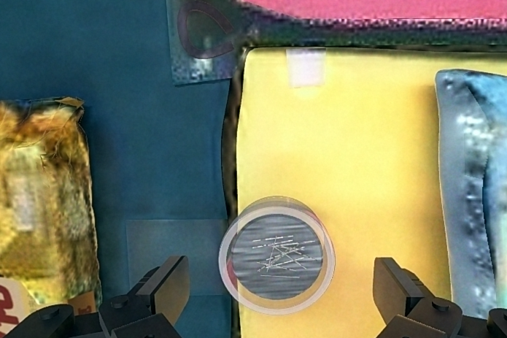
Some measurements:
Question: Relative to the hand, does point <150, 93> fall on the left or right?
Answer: left

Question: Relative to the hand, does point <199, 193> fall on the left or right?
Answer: left

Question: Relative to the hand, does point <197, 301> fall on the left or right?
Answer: left

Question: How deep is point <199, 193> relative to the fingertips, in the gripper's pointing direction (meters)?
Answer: around 0.056 meters

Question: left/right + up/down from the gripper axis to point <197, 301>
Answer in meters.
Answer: left 0.058 meters, then down 0.049 meters

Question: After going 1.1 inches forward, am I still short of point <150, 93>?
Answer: yes

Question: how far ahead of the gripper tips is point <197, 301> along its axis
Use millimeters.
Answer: around 55 millimeters

